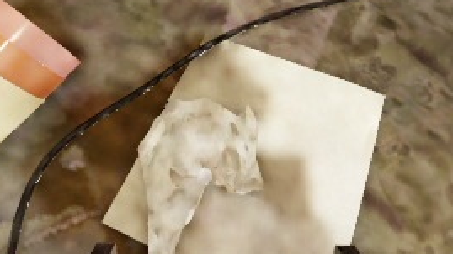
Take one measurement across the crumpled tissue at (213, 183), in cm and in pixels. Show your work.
Physical size ≈ 7.1 cm
Edges: (146, 190), (262, 179)
Size in pixels = √((262 - 146)² + (190 - 179)²) = 117 px
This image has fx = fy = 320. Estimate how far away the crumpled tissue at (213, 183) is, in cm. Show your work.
Distance from the camera = focal length · physical size / size in pixels = 320 · 7.1 / 117 = 19.4 cm
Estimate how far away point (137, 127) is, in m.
0.235
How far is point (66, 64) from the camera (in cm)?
21.5
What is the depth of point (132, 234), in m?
0.204
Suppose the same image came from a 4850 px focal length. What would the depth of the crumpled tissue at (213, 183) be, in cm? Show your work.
Distance from the camera = focal length · physical size / size in pixels = 4850 · 7.1 / 117 = 294.3 cm
